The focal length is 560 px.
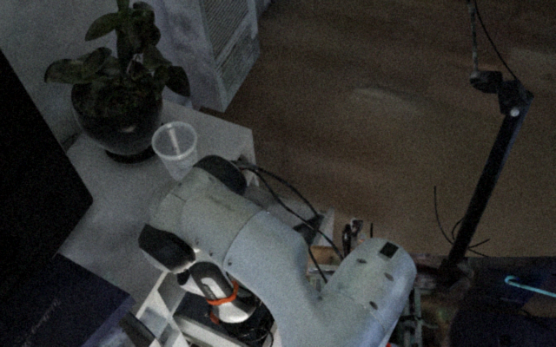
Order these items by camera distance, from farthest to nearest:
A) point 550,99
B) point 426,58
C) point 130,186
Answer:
point 426,58 → point 550,99 → point 130,186

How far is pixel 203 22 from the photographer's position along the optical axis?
1961mm

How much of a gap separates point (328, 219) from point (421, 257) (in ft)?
1.571

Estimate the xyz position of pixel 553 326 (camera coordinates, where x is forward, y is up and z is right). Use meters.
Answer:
(1.105, -0.304, 0.546)

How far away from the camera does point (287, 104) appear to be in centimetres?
250.4

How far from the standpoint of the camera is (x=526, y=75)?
8.326 ft

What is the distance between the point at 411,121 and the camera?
241.7cm

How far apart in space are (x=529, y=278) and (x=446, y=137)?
53.92 inches

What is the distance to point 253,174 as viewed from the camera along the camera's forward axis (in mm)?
1808

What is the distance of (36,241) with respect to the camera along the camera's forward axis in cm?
133.0

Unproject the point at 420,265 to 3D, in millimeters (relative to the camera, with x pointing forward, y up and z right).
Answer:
(1190, -197, 305)

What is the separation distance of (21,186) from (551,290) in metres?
1.185

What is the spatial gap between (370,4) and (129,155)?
1.743 m

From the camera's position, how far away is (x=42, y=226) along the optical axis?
1.331m

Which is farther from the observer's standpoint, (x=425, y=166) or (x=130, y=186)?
(x=425, y=166)

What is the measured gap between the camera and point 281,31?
277.5cm

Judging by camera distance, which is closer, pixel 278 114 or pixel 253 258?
pixel 253 258

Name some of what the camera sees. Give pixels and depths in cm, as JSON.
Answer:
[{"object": "potted plant", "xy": [112, 113], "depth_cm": 142.7}]
